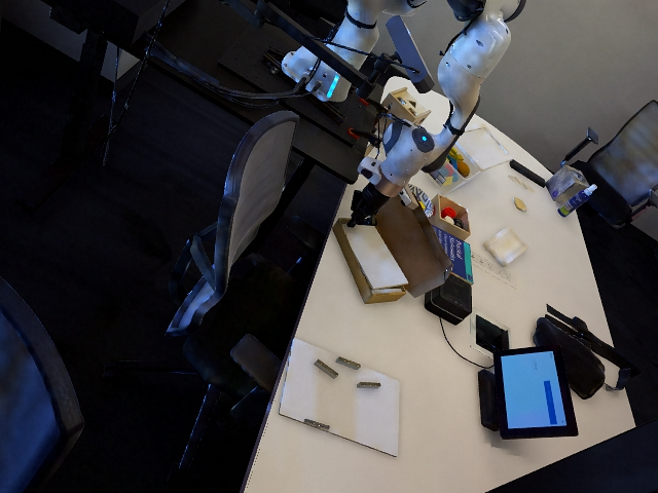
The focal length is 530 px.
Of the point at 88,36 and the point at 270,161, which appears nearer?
the point at 270,161

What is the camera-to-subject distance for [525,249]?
6.533 ft

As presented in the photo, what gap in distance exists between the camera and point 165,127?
2559mm

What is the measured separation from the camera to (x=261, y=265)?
1.71 metres

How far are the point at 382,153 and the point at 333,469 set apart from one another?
1167mm

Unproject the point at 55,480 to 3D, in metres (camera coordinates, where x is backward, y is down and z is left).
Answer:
(-1.484, 0.659, 0.772)

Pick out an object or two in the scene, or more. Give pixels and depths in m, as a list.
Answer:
- white board (337,405): 1.180 m
- black bag (581,375): 1.638 m
- black bar (533,175): 2.441 m

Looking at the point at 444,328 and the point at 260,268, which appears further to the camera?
the point at 260,268

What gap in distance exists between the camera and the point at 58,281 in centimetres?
183.2

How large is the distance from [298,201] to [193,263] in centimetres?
74.9

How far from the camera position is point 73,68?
7.918 feet

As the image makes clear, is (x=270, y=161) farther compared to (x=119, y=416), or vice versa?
(x=119, y=416)

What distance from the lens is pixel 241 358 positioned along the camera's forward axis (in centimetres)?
119.1

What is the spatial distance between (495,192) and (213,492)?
61.12 inches

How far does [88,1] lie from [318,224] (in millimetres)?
1573

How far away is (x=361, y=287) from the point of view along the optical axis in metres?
1.43

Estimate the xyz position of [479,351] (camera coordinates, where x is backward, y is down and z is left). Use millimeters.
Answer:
(-1537, 308, -440)

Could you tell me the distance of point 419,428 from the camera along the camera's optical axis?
1262 mm
